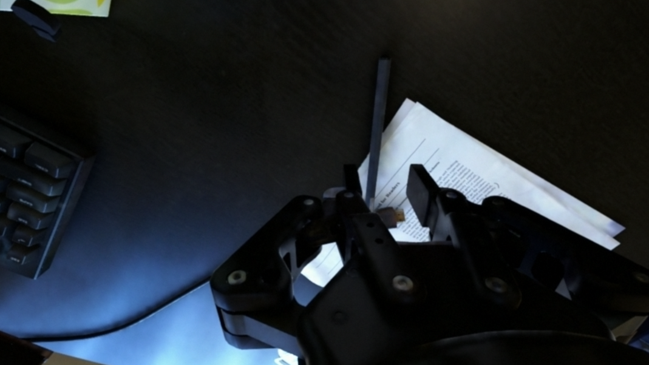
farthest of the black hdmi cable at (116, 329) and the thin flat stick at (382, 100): The black hdmi cable.
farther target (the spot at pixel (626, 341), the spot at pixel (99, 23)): The spot at pixel (99, 23).
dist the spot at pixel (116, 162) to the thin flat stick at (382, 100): 0.236 m.
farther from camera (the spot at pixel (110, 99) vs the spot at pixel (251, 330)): The spot at pixel (110, 99).
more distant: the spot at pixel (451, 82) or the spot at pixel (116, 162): The spot at pixel (116, 162).
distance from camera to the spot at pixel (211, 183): 0.257 m.
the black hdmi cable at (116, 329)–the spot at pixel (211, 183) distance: 0.277 m.
